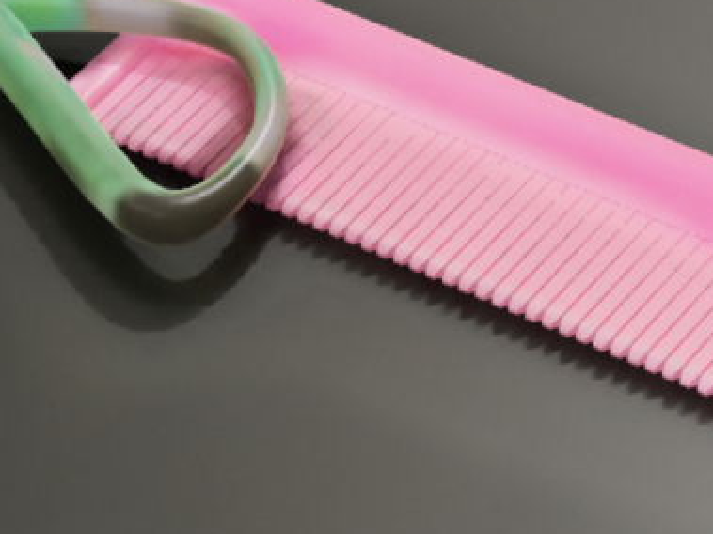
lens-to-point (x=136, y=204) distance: 49 cm
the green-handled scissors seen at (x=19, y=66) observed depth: 51 cm
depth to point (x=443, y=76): 51 cm
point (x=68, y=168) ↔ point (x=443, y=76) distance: 4 cm
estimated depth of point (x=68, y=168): 50 cm
